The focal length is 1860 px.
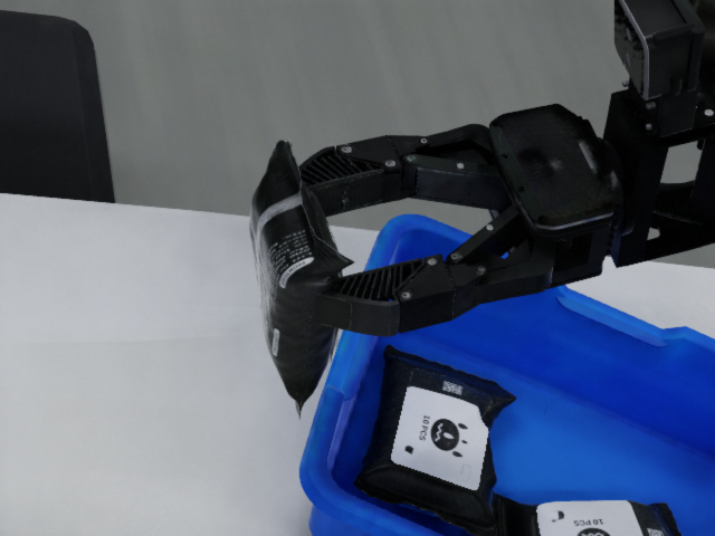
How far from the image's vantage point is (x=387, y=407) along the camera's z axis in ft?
3.722

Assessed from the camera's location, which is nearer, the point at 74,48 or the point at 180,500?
the point at 180,500

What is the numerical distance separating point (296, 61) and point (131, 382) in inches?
56.39

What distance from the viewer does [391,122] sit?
2.488 metres

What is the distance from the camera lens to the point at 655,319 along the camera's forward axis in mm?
1296

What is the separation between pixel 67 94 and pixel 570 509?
3.252 ft

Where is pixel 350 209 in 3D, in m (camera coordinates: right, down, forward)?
(-0.004, -0.031, 0.974)

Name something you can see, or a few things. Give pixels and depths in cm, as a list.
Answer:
- black packet (280, 210): 91.9 cm

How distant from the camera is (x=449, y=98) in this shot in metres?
2.557

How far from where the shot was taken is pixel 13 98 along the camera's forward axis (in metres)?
1.917

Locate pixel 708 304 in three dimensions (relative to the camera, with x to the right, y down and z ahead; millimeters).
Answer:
(250, 26, 1324)

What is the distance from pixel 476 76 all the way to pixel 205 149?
1.507ft

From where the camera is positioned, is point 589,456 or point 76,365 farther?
point 589,456

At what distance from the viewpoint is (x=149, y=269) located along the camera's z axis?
3.863 ft

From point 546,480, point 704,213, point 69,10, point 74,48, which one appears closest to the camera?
point 704,213

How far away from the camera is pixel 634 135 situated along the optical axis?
930mm

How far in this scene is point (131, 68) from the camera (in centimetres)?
239.5

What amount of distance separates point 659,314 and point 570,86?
1391 mm
